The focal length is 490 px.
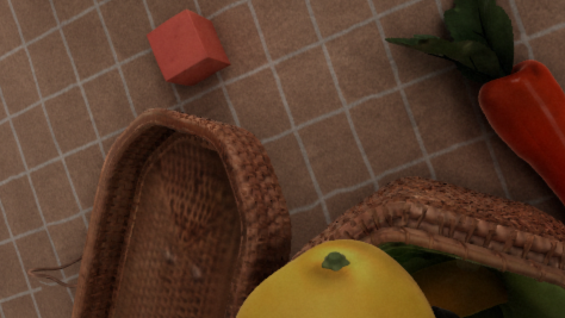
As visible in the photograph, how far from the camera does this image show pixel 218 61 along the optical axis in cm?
33.4

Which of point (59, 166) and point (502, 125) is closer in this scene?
point (502, 125)

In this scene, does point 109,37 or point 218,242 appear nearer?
point 218,242

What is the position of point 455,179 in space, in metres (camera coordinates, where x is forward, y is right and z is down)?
(0.304, 0.111, 0.013)

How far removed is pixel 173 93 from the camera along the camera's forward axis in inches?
14.53

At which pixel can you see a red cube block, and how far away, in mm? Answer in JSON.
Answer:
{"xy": [188, 62], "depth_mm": 324}

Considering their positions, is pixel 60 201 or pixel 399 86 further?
pixel 60 201

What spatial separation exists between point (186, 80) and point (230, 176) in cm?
11.4

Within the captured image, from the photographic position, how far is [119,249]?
37.9 centimetres

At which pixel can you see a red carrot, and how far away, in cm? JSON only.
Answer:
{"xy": [509, 110], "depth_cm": 25.6}

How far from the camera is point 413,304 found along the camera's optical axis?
122 millimetres

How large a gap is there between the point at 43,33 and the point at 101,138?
9.8 cm

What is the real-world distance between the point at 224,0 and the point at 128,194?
159mm

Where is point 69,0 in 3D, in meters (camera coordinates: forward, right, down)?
(0.395, -0.165, -0.123)

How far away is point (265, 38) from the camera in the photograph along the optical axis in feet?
1.119

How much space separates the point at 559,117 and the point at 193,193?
221mm

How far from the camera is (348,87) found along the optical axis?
0.324 meters

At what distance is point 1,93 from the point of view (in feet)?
1.395

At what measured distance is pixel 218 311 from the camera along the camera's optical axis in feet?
0.955
